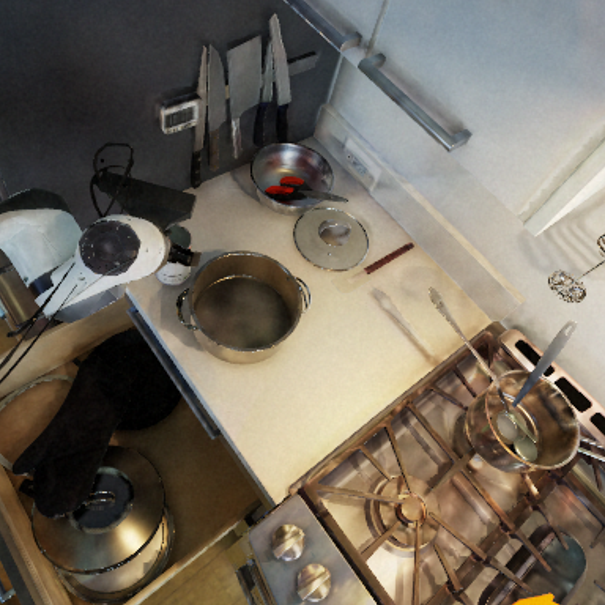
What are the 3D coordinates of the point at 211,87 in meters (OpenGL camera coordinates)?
(-0.170, 0.403, -0.935)

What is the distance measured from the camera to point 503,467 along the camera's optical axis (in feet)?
3.024

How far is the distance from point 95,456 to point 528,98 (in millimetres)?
1126

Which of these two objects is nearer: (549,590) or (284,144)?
(549,590)

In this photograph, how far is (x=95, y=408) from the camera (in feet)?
4.115

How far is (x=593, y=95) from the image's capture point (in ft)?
1.613

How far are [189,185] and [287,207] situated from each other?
0.238 meters

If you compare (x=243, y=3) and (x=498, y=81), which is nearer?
(x=498, y=81)

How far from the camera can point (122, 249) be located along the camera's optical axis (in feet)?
1.988

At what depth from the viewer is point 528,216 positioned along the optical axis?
0.612 meters

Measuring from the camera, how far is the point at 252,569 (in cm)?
95.0

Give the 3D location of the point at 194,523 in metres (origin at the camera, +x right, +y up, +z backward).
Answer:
(-0.265, -0.539, -1.262)

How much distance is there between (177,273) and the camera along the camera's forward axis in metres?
1.008

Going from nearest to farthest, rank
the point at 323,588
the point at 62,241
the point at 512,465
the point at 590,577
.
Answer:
the point at 62,241 < the point at 323,588 < the point at 512,465 < the point at 590,577

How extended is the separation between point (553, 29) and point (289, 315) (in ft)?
2.288

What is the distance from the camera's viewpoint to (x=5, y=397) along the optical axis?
1.289 meters

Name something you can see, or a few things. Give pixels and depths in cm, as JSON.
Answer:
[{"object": "steel mixing bowl", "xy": [268, 175], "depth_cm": 123.0}, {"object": "black oven mitt", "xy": [84, 416], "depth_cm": 123.5}]

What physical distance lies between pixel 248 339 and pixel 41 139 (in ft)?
1.671
